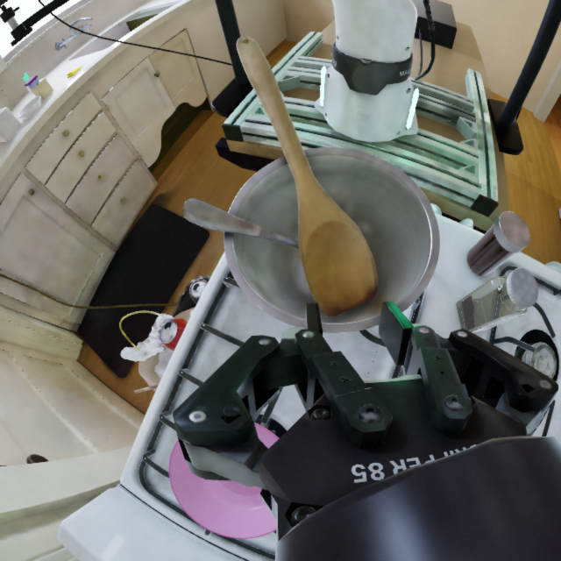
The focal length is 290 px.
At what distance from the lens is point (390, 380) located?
0.092 meters

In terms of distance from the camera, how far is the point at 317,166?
0.884 feet

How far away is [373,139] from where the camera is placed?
400 millimetres

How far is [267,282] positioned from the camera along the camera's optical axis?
0.282 metres

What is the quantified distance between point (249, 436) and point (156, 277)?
1480 millimetres

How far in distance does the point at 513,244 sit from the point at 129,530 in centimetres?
51.8

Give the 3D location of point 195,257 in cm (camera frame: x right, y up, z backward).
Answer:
(-43.5, 12.0, -142.8)

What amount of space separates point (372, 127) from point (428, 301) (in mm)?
273

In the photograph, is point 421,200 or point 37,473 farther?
point 37,473

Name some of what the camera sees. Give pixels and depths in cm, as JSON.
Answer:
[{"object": "drawer", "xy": [62, 191], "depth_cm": 100.1}, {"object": "sink door", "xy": [127, 100], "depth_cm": 113.3}, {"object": "wooden spoon", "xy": [337, 246], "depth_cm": 25.9}, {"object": "stove grate", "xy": [507, 338], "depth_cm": 25.4}]

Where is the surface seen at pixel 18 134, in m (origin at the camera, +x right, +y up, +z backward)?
(-1.077, 0.601, -0.714)

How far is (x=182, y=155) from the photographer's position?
174.9cm

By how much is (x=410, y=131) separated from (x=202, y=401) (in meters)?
0.493

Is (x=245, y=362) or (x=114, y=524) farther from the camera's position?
(x=114, y=524)

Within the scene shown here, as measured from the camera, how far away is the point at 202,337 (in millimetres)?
332

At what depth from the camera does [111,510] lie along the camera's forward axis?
216 millimetres

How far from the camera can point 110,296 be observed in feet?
4.591

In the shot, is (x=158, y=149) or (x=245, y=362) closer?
(x=245, y=362)
